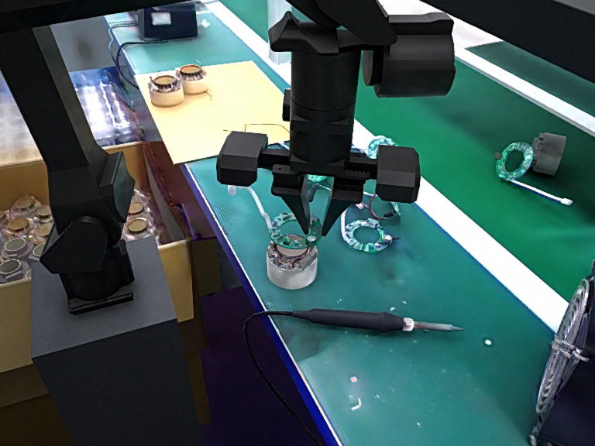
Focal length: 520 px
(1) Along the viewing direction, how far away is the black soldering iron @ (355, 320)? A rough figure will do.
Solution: Roughly 0.52m from the viewpoint.
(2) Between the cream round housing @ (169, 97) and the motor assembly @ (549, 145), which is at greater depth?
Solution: It's the cream round housing.
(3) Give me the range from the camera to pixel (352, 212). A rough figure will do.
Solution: Estimated at 0.68m.
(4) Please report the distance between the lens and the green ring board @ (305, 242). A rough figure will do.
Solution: About 0.54m.
